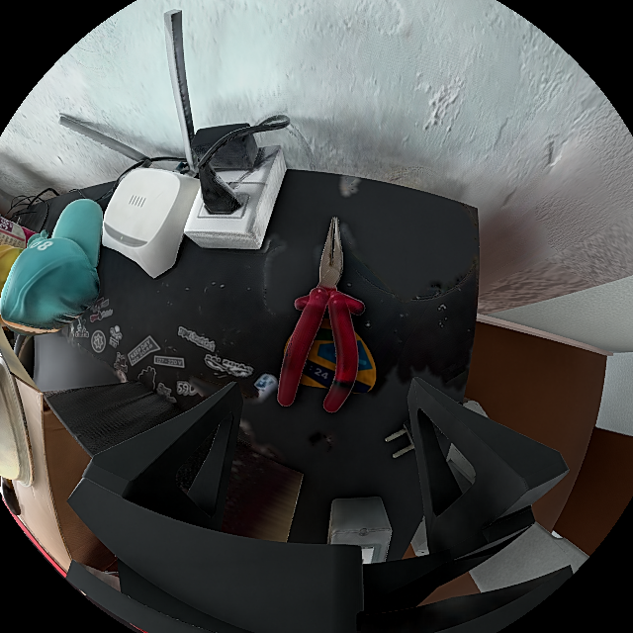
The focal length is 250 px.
Q1. distance from camera to the white router @ <151, 228>?
Options: 39.8 cm | 128.3 cm | 71.4 cm | 22.1 cm
A1. 22.1 cm

Q2. what is distance between point <183, 187> and point <188, 432>
Options: 26.2 cm | 12.4 cm
A2. 26.2 cm

Q3. nearer the camera? point <430, 401> or the red handled pliers @ <299, 348>
Options: point <430, 401> | the red handled pliers @ <299, 348>
A3. point <430, 401>

Q4. How long would a straight line from the red handled pliers @ <299, 348> to the white socket box @ <257, 178> be?
Options: 15.8 cm | 22.2 cm
A4. 15.8 cm

Q5. What's the distance from my viewpoint to the turquoise cap @ <66, 283>?
Options: 33.2 cm | 19.3 cm | 6.5 cm | 11.2 cm
A5. 19.3 cm

